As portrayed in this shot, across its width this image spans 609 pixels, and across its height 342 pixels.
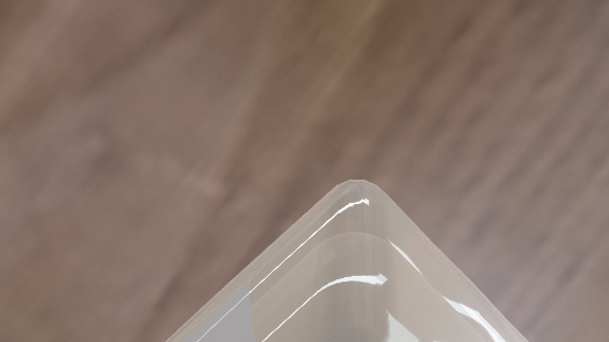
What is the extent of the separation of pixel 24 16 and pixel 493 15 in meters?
0.064

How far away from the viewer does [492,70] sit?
0.603 feet

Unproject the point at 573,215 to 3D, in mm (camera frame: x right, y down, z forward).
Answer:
(38, 6, 186)

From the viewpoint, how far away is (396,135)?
0.186 m

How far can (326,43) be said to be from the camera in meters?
0.184

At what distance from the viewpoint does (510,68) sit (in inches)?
7.23

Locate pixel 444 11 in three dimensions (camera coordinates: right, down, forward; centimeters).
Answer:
(1.9, -2.2, 18.3)

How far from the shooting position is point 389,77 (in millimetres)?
184

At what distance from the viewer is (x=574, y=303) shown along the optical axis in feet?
0.616

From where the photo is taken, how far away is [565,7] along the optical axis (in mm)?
182

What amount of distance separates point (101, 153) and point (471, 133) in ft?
0.169

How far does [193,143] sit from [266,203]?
0.013 m

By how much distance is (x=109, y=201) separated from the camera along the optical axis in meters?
0.189

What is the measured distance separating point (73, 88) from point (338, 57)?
3.7cm

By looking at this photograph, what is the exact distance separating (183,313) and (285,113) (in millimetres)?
32

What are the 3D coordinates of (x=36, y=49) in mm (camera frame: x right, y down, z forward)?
(-37, -17, 186)

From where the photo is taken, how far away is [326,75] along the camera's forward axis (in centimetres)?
18.5
